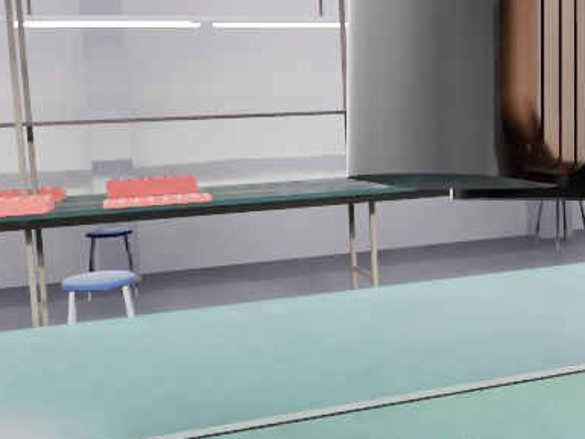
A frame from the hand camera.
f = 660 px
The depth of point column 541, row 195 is 2.5 inches.
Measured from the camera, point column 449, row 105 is 1.7 inches away.
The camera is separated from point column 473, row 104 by 1.7 inches.
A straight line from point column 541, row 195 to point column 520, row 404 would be 27.2 inches long.
